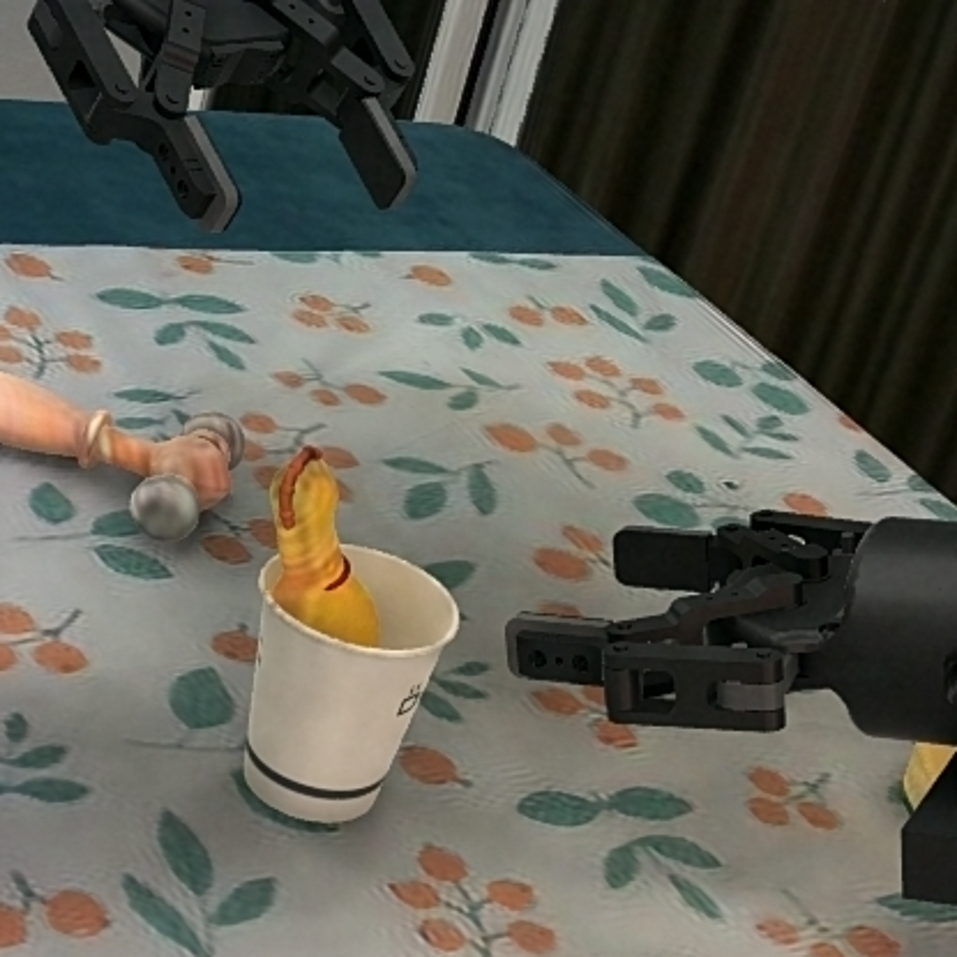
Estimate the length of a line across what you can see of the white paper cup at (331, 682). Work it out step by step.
True span ~ 6.3 cm
Opposite edges: (253, 677), (424, 690)
Span in the image = sqrt((424 - 253)**2 + (690 - 677)**2) = 171 px
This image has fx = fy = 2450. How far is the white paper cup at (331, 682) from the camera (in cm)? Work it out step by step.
Distance from the camera = focal length * true span / span in the image = 2450 * 6.3 / 171 = 90.3 cm
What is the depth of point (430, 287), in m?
1.394
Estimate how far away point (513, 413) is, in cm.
128.2
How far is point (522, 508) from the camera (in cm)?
119.4
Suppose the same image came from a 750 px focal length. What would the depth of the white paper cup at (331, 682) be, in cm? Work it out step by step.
Distance from the camera = focal length * true span / span in the image = 750 * 6.3 / 171 = 27.6 cm
